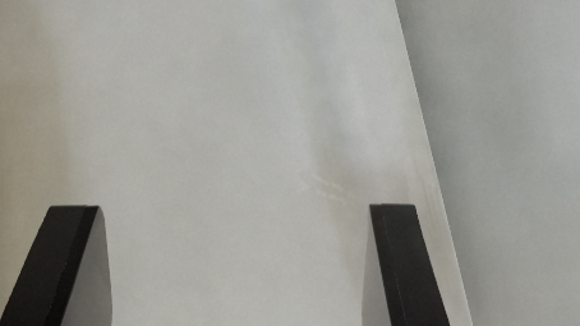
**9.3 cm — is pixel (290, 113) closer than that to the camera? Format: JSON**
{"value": false}

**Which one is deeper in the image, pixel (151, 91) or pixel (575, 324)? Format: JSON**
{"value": "pixel (575, 324)"}

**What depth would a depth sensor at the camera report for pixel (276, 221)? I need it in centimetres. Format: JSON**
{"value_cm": 19.2}

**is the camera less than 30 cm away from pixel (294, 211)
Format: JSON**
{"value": true}

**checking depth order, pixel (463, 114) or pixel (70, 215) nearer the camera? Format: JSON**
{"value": "pixel (70, 215)"}

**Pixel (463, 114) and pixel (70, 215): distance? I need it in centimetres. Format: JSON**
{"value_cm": 12.4}

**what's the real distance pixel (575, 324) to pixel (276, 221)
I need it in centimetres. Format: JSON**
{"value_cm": 10.3}

